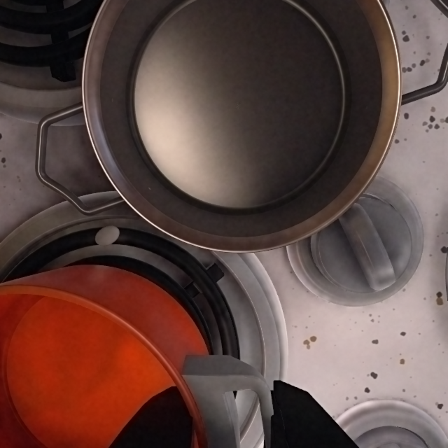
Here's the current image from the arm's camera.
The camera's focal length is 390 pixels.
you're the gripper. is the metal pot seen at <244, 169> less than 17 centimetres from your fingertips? Yep
